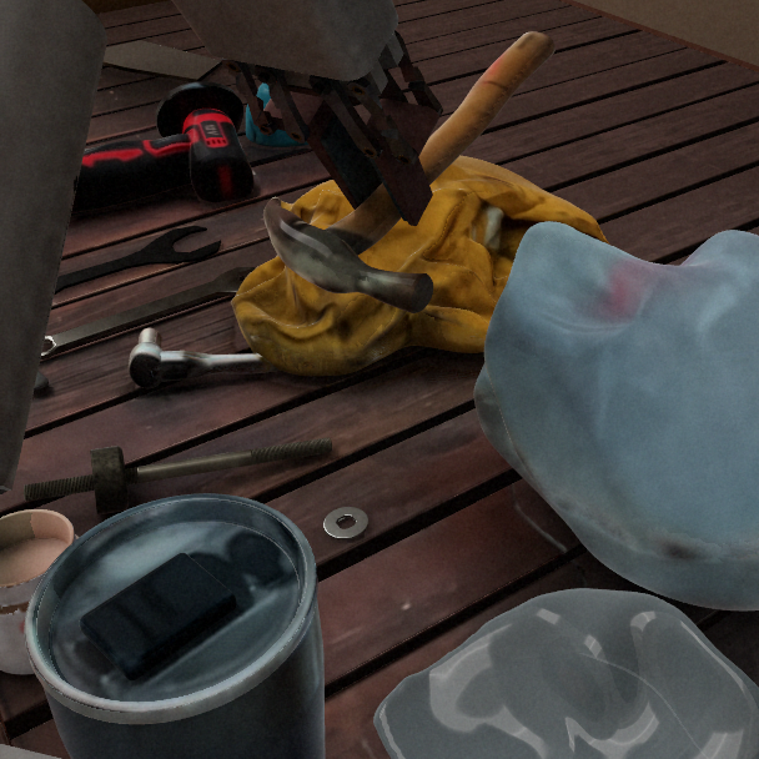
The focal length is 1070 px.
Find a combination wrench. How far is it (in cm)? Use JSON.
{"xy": [125, 320], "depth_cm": 76.7}
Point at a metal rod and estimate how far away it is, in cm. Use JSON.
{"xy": [111, 471], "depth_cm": 58.6}
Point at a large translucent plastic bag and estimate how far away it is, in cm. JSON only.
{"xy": [618, 371], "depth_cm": 47.0}
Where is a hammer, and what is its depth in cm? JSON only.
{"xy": [313, 252], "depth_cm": 49.0}
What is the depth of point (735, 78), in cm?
118.8
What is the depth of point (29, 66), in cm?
19.9
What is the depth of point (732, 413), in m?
0.463
